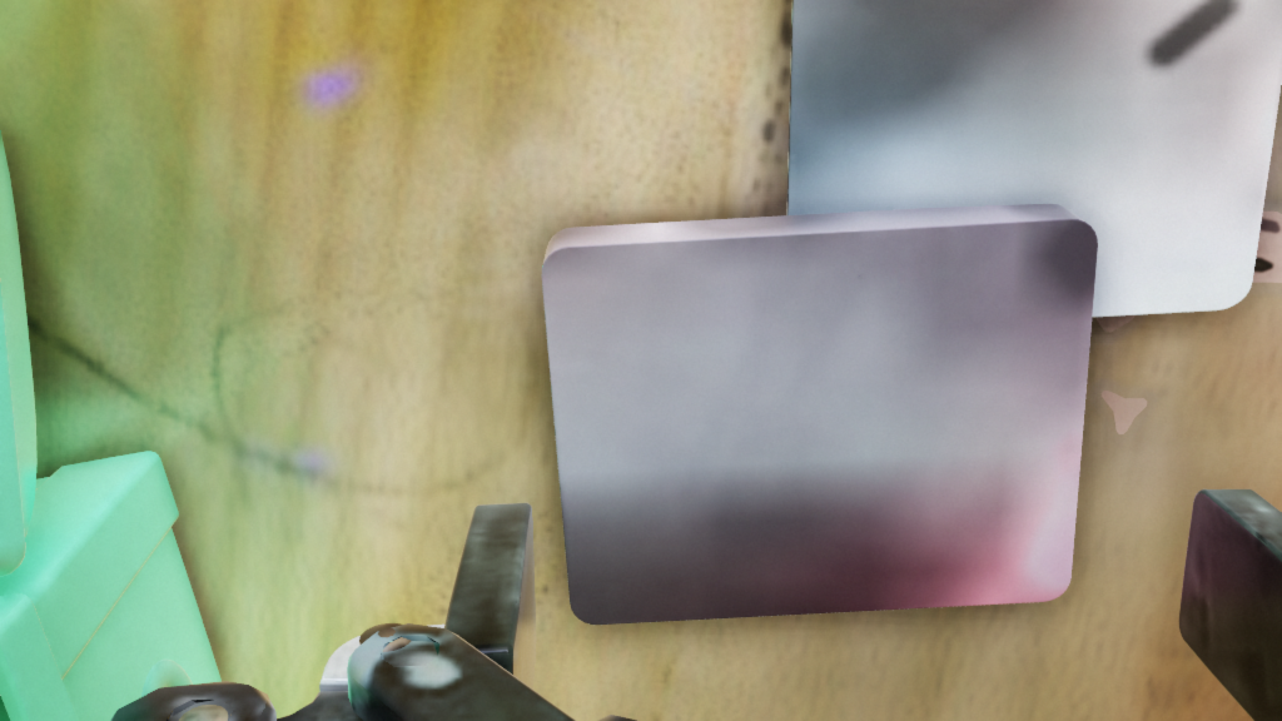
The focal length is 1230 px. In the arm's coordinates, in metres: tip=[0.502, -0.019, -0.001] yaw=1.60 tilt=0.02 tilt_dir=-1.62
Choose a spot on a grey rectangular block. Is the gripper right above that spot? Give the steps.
Grey rectangular block: pixel (888, 467)
Going straight down, the gripper lands at: (830, 493)
Gap right in the picture ≈ 0.009 m
Gap up in the picture ≈ 0.004 m
Picture right, in the arm's axes = (cos(yaw), sin(yaw)) = (cos(1.60), sin(1.60)) = (-0.029, 1.000)
Picture up, in the arm's axes = (-sin(yaw), cos(yaw)) = (-1.000, -0.029)
Move = gap right × picture right + gap up × picture up = 0.009 × (-0.029, 1.000) + 0.004 × (-1.000, -0.029) = (-0.004, 0.009) m
Goal = tip + move = (0.502, -0.019) + (-0.004, 0.009) = (0.498, -0.010) m
Distance to move = √((-0.004)² + 0.009²) = 0.010 m
Lined up (within 0.02 m)? 0.010 < 0.02, so yes
